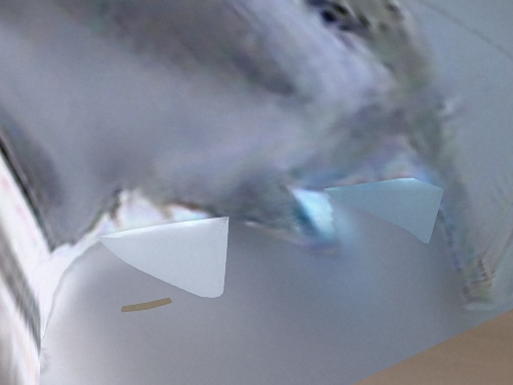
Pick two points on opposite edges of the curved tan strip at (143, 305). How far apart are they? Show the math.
True span ≈ 1.9 cm
Opposite edges: (121, 310), (172, 300)
Apparent span = √((172 − 121)² + (310 − 300)²) = 52 px
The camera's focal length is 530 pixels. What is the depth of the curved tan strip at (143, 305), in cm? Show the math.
Depth = focal length × true span / apparent span = 530 × 1.9 / 52 = 19.4 cm
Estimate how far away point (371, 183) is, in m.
0.213
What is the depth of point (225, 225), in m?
0.205
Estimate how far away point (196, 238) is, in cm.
19.4
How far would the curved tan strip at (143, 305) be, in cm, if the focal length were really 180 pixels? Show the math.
Depth = focal length × true span / apparent span = 180 × 1.9 / 52 = 6.6 cm
